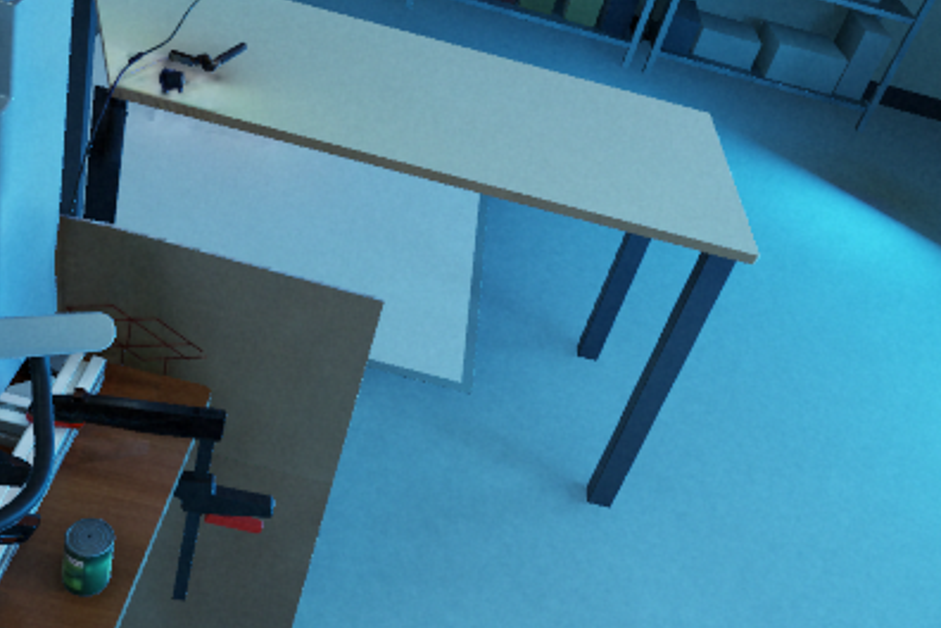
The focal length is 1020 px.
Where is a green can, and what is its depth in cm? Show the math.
Position in the image: (93, 536)
Opposite edges: (84, 596), (90, 518)
Size in pixels = √((90 − 84)² + (596 − 518)²) = 78 px
Real size ≈ 7.2 cm
Distance from the camera = focal length × real size / size in pixels = 1020 × 7.2 / 78 = 94.2 cm
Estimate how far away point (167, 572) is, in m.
1.46
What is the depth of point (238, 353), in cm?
122.8
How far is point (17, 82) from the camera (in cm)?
87.2
